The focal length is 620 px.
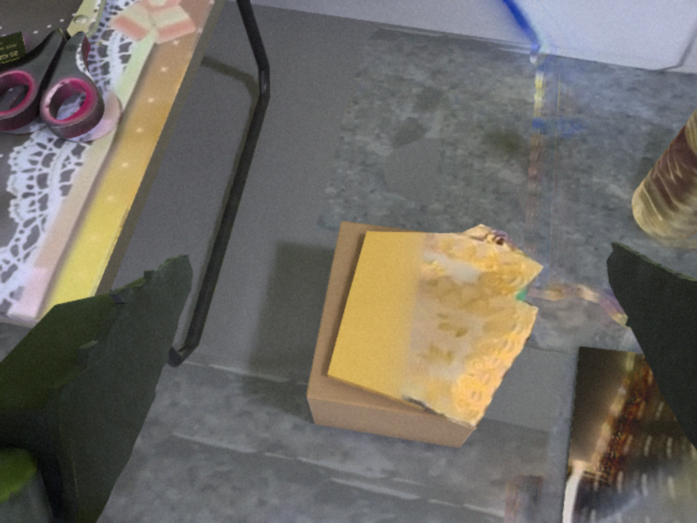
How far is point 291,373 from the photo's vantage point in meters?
0.491

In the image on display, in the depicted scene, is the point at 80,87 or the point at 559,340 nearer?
the point at 80,87

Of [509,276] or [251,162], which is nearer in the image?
[509,276]

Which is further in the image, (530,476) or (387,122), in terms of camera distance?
(387,122)

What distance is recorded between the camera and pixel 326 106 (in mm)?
614

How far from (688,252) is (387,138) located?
0.286 meters

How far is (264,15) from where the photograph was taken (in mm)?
673

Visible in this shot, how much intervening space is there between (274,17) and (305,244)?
0.284 metres

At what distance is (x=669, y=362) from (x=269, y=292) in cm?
44.0

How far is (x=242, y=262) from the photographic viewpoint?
53.7 centimetres

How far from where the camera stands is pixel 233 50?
2.133 feet

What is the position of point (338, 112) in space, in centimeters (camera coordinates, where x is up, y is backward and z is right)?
(14.7, -61.0, -1.0)

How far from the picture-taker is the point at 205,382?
489 millimetres

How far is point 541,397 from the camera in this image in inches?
18.83

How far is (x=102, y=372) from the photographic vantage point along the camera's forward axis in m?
0.084

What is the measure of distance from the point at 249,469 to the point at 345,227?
0.635ft

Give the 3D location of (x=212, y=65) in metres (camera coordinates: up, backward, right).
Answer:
(0.204, -0.641, -0.141)
